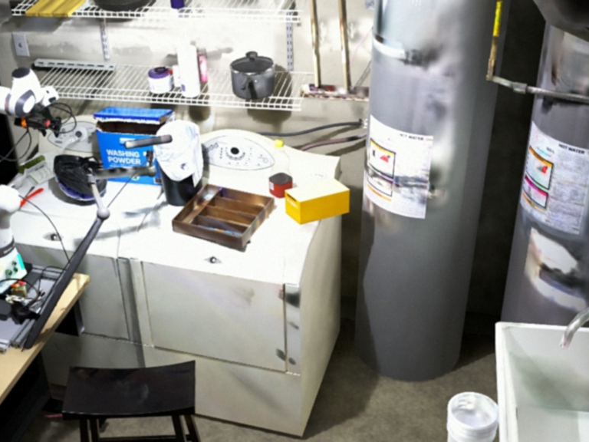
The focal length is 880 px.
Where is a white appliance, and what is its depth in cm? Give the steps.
Location: (193, 304)
Opposite edges: (145, 288), (285, 309)
Span in the image = √((285 - 145)² + (309 - 288)²) = 142 px
Actual span ≈ 56.9 cm
Distance from the camera = focal length · actual span / span in the image = 880 · 56.9 / 142 = 352.6 cm
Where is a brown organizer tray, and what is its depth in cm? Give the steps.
Location: (212, 204)
Opposite edges: (185, 205), (262, 223)
Span in the image = √((262 - 185)² + (223 - 205)²) = 79 px
Actual span ≈ 32.1 cm
Distance from the camera = focal length · actual span / span in the image = 880 · 32.1 / 79 = 357.6 cm
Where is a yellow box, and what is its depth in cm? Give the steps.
Location: (331, 202)
Opposite edges: (285, 209), (349, 193)
Span in the image = √((349 - 285)² + (209 - 193)²) = 66 px
Actual span ≈ 25.6 cm
Distance from the camera = focal length · actual span / span in the image = 880 · 25.6 / 66 = 341.3 cm
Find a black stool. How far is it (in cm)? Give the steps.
Location: (146, 390)
Opposite edges: (62, 407), (195, 401)
Span in the image = √((195 - 62)² + (407 - 401)²) = 133 px
Actual span ≈ 45.4 cm
Distance from the camera = focal length · actual span / span in the image = 880 · 45.4 / 133 = 300.4 cm
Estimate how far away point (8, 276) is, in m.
3.336
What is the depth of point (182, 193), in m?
3.485
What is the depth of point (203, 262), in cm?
334.2
